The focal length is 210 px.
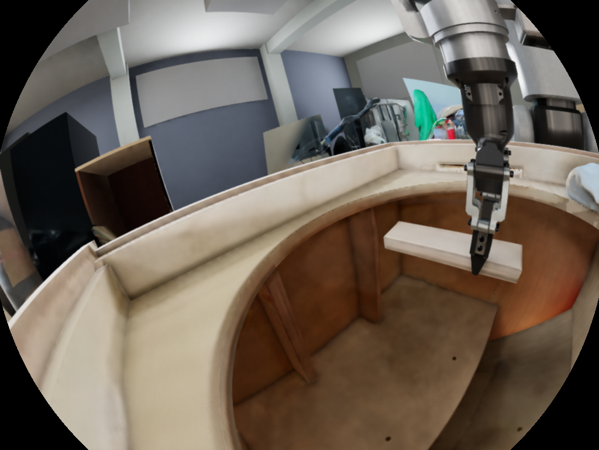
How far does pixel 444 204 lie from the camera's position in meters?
0.377

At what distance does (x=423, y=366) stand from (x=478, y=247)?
0.284 m

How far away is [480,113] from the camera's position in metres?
0.105

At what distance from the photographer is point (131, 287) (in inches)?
6.66

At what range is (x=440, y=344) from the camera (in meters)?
0.308

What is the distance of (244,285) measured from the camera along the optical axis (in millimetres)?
163

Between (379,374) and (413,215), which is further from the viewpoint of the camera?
(413,215)

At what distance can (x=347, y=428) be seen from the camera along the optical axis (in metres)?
0.221

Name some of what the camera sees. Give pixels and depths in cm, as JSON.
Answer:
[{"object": "wooden block", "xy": [439, 239], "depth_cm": 21.0}]

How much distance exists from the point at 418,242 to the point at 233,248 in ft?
0.706

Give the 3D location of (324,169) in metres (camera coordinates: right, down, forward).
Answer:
(0.037, -0.080, 0.296)

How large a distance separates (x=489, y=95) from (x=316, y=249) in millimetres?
304

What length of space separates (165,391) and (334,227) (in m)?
0.321

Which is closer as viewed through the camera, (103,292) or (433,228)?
(103,292)

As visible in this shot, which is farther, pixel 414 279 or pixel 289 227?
pixel 414 279

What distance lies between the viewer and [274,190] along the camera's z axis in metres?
0.255

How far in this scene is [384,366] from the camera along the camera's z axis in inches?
12.31

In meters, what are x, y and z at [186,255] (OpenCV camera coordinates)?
(-0.121, 0.033, 0.205)
